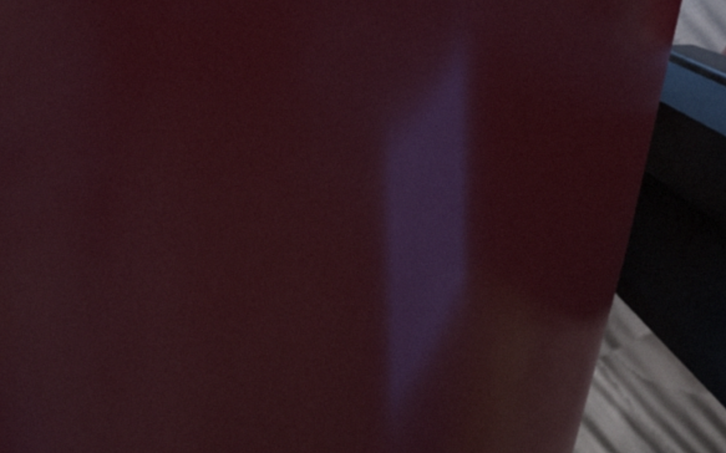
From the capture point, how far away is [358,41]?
0.171 ft

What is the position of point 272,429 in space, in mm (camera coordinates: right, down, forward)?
(-5, 12, 62)

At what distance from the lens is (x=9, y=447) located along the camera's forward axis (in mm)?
62

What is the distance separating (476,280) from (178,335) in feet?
0.059

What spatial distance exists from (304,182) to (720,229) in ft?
0.150

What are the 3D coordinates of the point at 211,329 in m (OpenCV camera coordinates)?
(-0.009, 0.006, 0.058)

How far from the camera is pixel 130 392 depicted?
5.9 centimetres

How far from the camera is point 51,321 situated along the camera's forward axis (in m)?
0.057

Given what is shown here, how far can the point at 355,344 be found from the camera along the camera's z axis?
61 millimetres

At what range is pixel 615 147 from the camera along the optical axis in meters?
0.069

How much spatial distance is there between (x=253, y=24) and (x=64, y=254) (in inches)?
0.65

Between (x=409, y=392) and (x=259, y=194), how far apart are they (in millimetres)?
17

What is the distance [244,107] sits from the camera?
0.171 ft

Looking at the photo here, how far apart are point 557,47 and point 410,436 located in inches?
1.00

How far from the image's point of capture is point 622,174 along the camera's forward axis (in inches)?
2.83

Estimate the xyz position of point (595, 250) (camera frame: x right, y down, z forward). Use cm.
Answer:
(1.5, 0.2, 7.2)

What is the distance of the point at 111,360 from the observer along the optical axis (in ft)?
0.191
